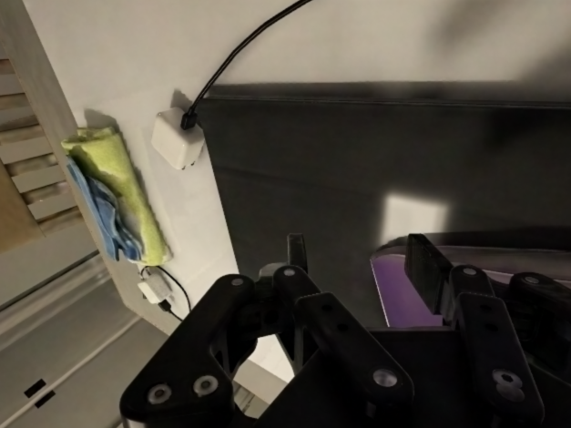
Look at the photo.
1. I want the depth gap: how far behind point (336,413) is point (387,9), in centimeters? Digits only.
11.9
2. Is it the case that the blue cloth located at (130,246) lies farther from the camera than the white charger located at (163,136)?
Yep
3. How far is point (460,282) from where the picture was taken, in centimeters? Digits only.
11.6
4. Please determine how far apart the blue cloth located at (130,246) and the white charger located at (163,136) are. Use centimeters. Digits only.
23.6
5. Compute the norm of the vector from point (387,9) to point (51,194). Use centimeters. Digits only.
79.1
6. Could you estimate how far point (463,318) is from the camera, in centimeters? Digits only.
9.3
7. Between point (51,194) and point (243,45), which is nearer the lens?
point (243,45)
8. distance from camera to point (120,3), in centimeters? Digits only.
31.1
